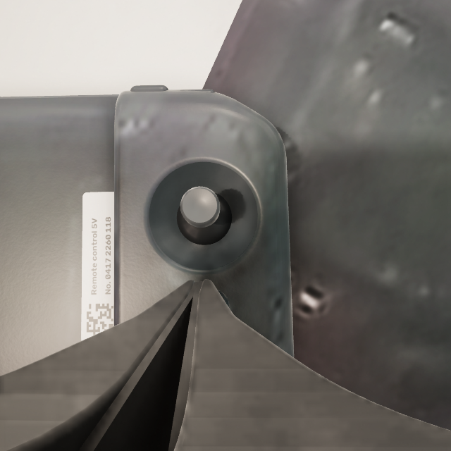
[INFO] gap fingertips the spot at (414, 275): 0.074 meters
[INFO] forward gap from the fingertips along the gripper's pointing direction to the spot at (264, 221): 0.016 meters
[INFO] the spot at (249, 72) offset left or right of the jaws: right 0.014 meters
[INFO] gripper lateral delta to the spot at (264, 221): right 0.017 meters
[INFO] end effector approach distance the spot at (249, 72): 0.074 meters
